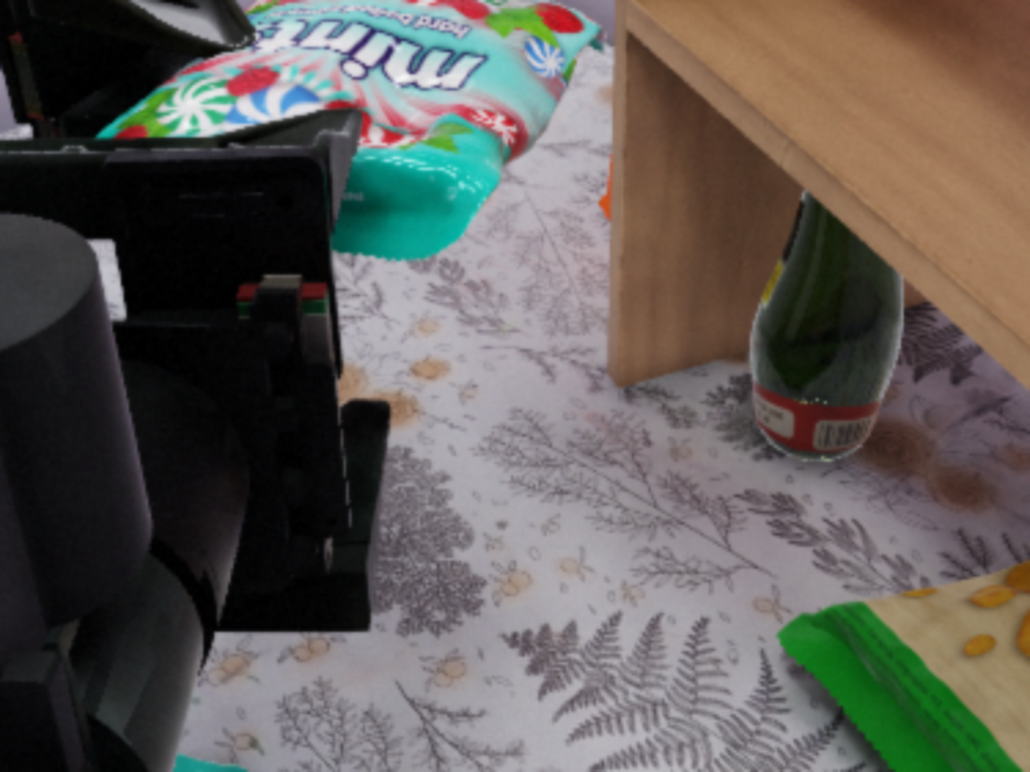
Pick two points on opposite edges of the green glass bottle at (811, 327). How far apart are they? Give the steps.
True span ≈ 6.8 cm
Edges: (758, 309), (897, 358)
Span in pixels = √((897 − 758)² + (358 − 309)²) = 147 px
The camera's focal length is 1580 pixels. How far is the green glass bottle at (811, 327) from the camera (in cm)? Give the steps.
Distance = focal length × true span / span in pixels = 1580 × 6.8 / 147 = 73.1 cm
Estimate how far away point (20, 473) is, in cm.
25.0
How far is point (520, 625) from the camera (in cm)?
69.3
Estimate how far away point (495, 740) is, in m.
0.644
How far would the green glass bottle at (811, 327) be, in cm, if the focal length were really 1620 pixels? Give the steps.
Distance = focal length × true span / span in pixels = 1620 × 6.8 / 147 = 74.9 cm
